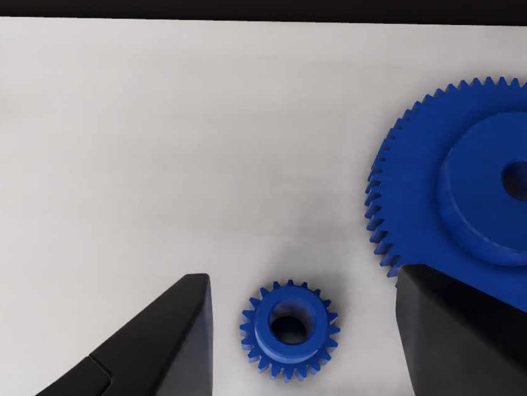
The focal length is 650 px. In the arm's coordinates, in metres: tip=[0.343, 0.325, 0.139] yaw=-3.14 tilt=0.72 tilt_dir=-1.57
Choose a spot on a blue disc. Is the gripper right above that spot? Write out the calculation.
Blue disc: pixel (492, 183)
Going straight down, the gripper lands at: (290, 333)
Offset right in the image ~ 0.045 m
Offset up in the image ~ 0.028 m
Image right, in the arm's axes = (cos(yaw), sin(yaw)) = (cos(-3.14), sin(-3.14)) = (-1.000, -0.002)
Image up, in the arm's axes = (-sin(yaw), cos(yaw)) = (0.002, -1.000)
Move = offset right * image right + offset up * image up = 0.045 * (-1.000, -0.002) + 0.028 * (0.002, -1.000) = (-0.045, -0.028) m
Goal = tip + move = (0.343, 0.325) + (-0.045, -0.028) = (0.298, 0.297) m
Distance to move = sqrt((-0.045)**2 + (-0.028)**2) = 0.053 m
Lined up (within 0.02 m)? 0.053 >= 0.02, so no
